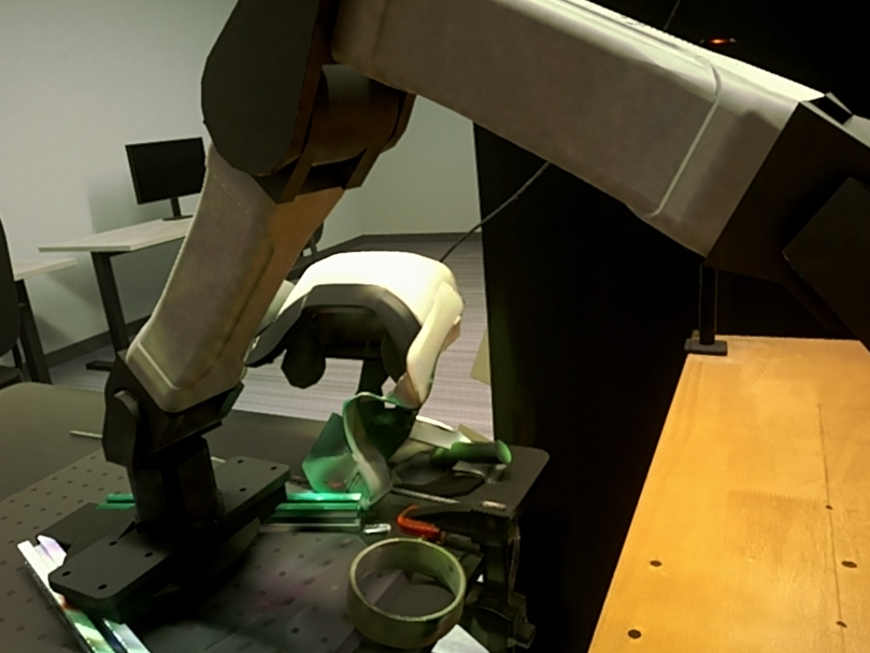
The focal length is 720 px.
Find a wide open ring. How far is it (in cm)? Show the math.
Pixel: (389, 632)
Edge pixels: (348, 582), (463, 604)
Size in the image = √((463 - 348)² + (604 - 582)²) = 117 px
Actual size ≈ 8.3 cm
Depth = focal length × actual size / size in the image = 720 × 8.3 / 117 = 51.1 cm
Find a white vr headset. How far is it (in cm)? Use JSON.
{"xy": [325, 302], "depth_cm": 64.8}
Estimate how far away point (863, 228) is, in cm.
21.0
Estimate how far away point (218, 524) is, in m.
0.562
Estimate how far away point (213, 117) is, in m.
0.345
